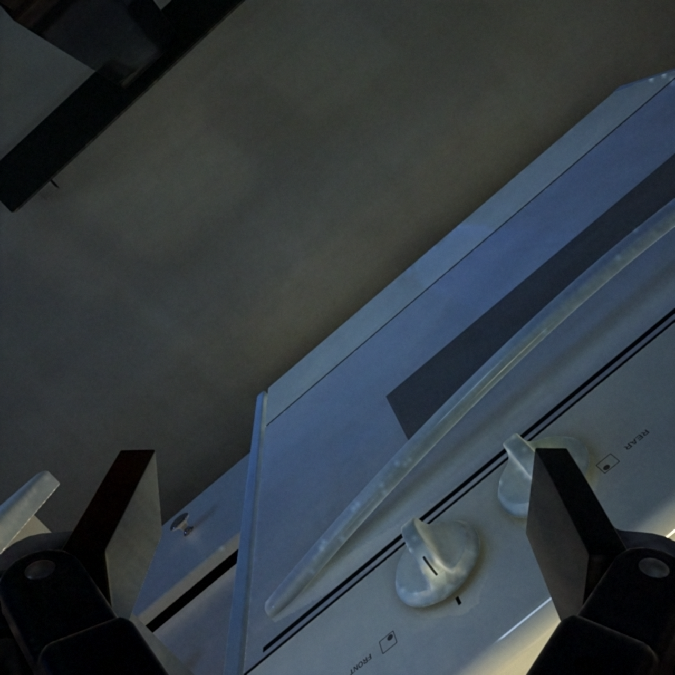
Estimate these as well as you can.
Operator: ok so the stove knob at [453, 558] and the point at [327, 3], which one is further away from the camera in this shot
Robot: the point at [327, 3]
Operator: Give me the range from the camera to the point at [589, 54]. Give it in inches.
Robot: around 48.2 inches
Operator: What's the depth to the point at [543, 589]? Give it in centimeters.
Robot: around 35.6 centimeters
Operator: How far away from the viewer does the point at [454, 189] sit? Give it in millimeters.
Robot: around 1247 millimeters
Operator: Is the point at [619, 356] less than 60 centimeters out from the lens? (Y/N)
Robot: Y
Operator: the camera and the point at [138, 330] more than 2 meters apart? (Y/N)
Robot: N
